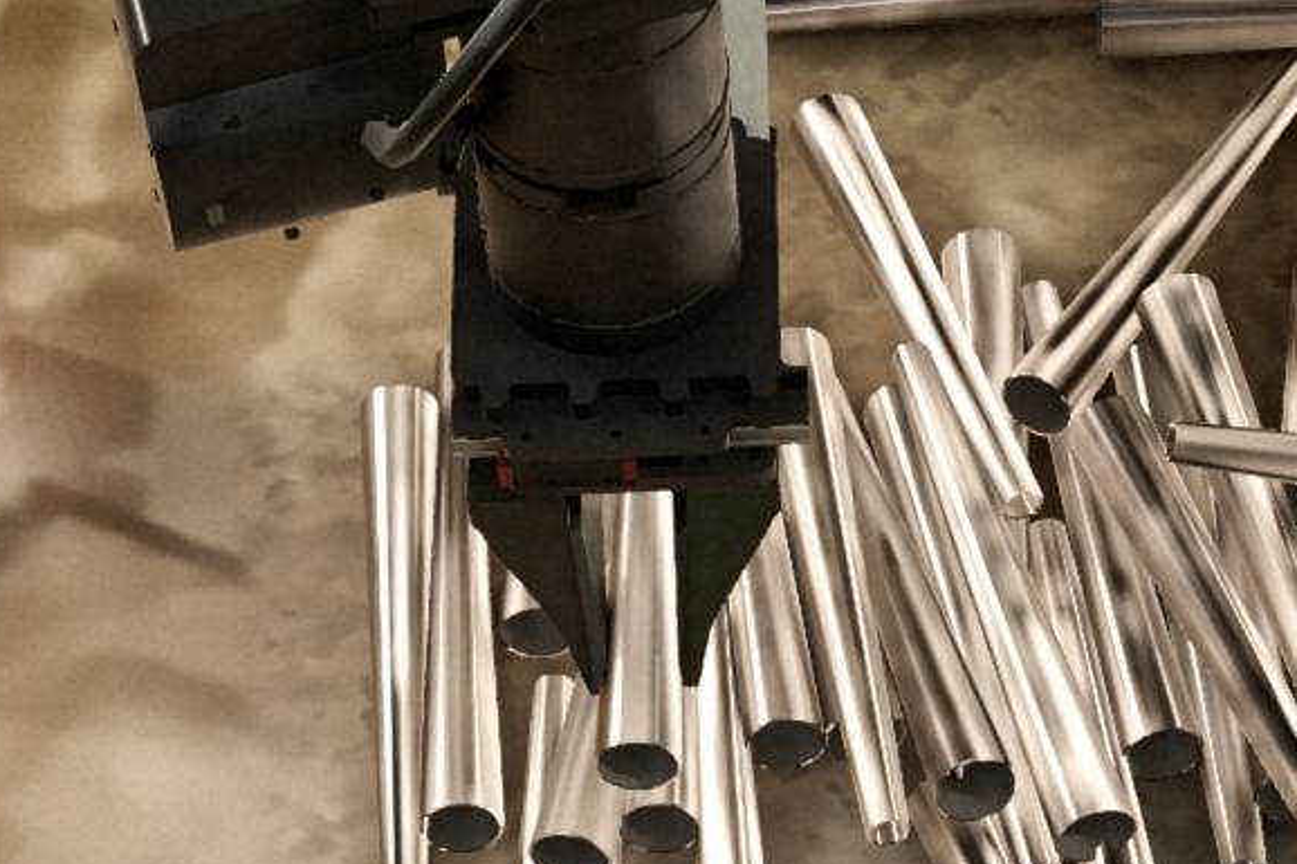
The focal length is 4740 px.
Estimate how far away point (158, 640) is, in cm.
121.6
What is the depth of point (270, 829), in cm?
117.6
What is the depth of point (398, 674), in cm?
118.4
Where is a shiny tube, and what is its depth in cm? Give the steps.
Pixel: (1127, 490)
Edge pixels: (1177, 621), (1236, 586)
Span in the image = sqrt((1236 - 1177)^2 + (621 - 586)^2) = 69 px
Physical span ≈ 1.7 cm
Distance = focal length * physical span / span in the image = 4740 * 1.7 / 69 = 116.8 cm
